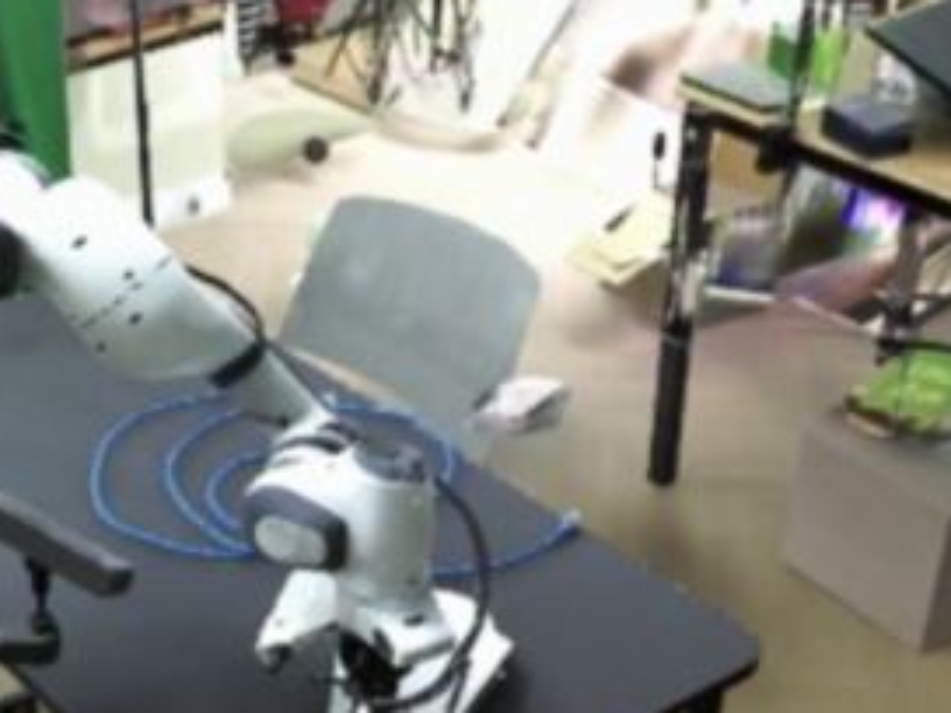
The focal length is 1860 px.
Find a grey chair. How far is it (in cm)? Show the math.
Location: (382, 277)
Edge pixels: (397, 394), (495, 234)
Size in the image = √((495 − 397)² + (394 − 234)²) = 188 px
Actual size ≈ 29.6 cm
Distance from the camera = focal length × actual size / size in the image = 1860 × 29.6 / 188 = 292.9 cm
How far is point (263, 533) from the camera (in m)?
1.71
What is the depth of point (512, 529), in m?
2.26
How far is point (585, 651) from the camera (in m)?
2.06
